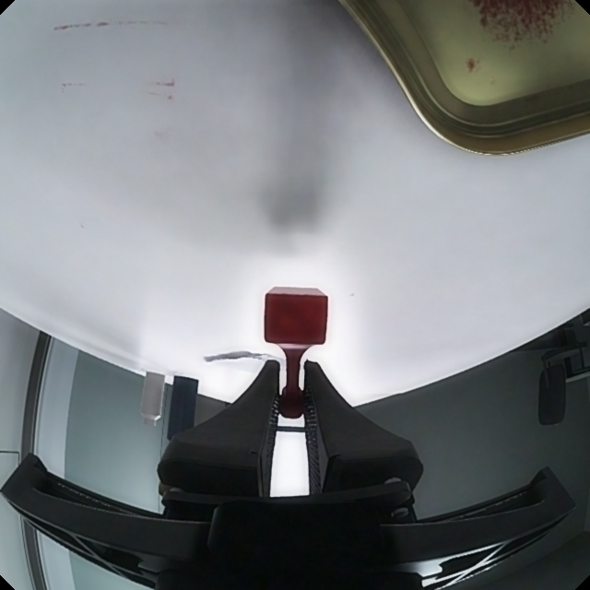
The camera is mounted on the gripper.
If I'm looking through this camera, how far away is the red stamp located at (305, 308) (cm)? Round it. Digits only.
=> 9
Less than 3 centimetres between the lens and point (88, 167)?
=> no
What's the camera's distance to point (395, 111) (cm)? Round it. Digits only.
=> 6
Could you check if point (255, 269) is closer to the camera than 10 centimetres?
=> no
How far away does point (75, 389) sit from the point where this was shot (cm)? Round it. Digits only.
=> 91
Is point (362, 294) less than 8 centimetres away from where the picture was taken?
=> no
